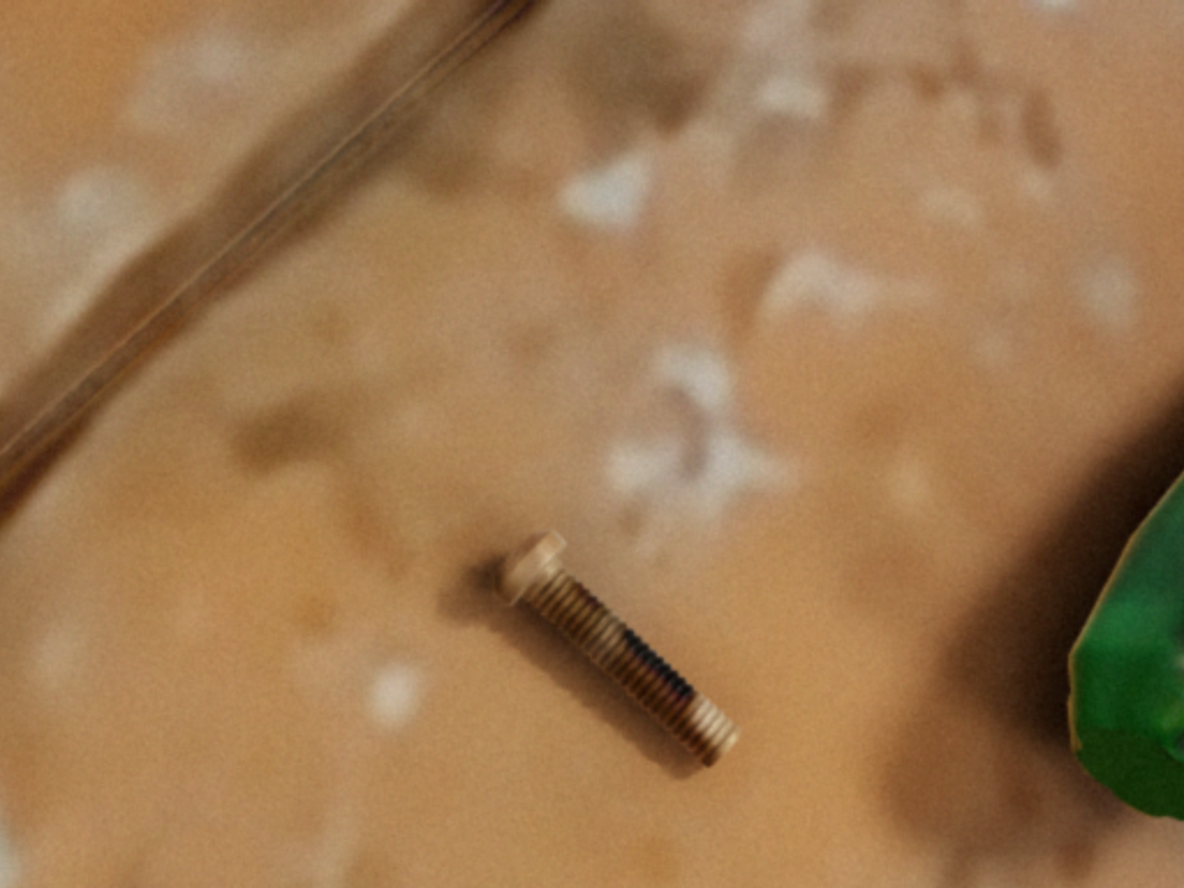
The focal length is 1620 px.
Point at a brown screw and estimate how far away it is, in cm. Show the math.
Pixel: (630, 662)
Endpoints: (513, 551), (719, 758)
Apparent size = sqrt((719 - 513)^2 + (758 - 551)^2) = 292 px
Physical size ≈ 2.9 cm
Depth = focal length * physical size / apparent size = 1620 * 2.9 / 292 = 16.1 cm
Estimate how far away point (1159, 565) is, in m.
0.157
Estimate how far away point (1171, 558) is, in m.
0.157
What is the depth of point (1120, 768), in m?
0.155
